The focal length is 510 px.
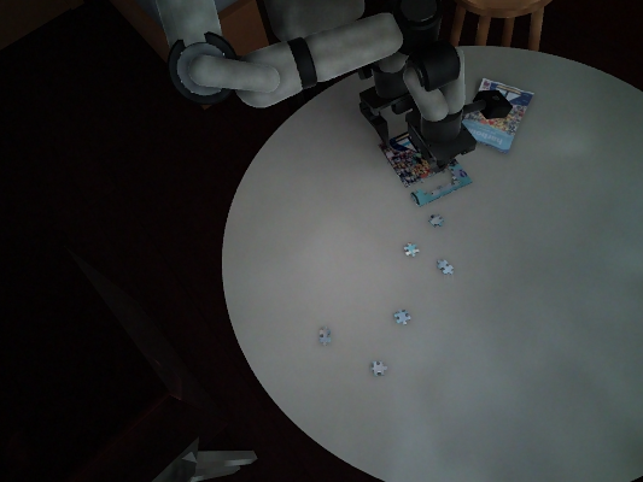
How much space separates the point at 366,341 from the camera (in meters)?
0.75

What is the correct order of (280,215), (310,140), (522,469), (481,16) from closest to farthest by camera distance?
(522,469) → (280,215) → (310,140) → (481,16)

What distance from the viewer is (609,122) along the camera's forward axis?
2.815ft

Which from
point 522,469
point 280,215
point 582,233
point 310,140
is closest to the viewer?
point 522,469

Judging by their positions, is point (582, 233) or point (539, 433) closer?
point (539, 433)

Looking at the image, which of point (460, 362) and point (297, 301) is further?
point (297, 301)

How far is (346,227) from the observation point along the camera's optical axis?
843mm

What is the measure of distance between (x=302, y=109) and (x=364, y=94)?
17.6cm

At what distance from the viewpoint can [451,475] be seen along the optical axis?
0.65 meters

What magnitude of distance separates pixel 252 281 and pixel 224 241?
94 mm

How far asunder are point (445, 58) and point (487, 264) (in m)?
0.31

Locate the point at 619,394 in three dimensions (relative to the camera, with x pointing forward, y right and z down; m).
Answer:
(0.664, 0.384, 0.199)

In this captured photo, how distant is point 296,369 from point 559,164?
53.4cm

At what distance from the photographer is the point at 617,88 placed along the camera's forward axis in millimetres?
887

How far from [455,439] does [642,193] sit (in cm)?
47.5

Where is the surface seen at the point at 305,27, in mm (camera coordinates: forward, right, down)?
(904, -28, -379)

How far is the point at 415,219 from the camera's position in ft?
2.72

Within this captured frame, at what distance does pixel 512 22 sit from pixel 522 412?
144.6cm

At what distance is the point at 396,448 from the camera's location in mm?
675

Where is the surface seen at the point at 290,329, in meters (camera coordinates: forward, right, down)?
(0.775, -0.048, 0.135)

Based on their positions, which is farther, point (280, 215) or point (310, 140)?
point (310, 140)

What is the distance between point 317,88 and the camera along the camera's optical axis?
47.28 inches

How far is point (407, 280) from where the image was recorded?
783mm
